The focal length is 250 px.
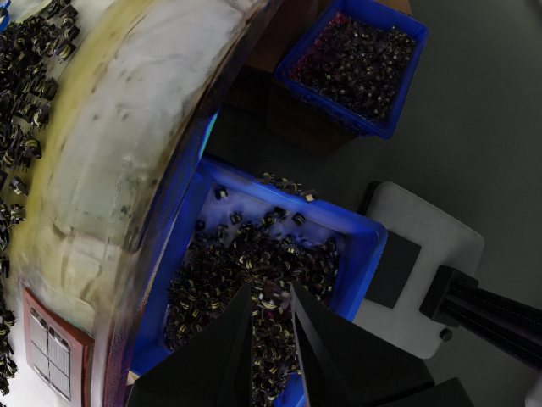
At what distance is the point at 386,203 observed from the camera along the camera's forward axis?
628 millimetres

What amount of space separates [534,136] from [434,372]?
4.608 ft

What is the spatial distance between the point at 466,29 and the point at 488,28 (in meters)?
0.285

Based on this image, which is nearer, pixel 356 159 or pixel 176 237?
pixel 176 237

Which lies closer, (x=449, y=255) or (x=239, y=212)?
(x=239, y=212)

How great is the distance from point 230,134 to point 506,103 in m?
1.449

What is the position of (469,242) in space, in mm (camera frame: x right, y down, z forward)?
(639, 124, 604)

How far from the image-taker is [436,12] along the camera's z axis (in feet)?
2.799

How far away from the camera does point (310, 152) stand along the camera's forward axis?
84.8 centimetres

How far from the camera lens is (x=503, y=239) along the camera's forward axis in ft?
2.567

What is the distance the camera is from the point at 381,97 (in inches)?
15.84

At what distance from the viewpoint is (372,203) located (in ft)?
2.175

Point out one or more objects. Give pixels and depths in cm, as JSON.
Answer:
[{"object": "test plate", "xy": [58, 369], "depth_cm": 10.8}, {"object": "coil", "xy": [63, 49], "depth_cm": 11.5}, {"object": "blue bin", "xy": [391, 19], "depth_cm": 42.5}]

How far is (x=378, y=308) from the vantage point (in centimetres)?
61.1

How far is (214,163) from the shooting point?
28.2 cm

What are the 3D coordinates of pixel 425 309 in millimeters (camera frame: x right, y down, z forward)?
(448, 308, 569)

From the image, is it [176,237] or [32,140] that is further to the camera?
[176,237]

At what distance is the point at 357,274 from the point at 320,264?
5.0cm
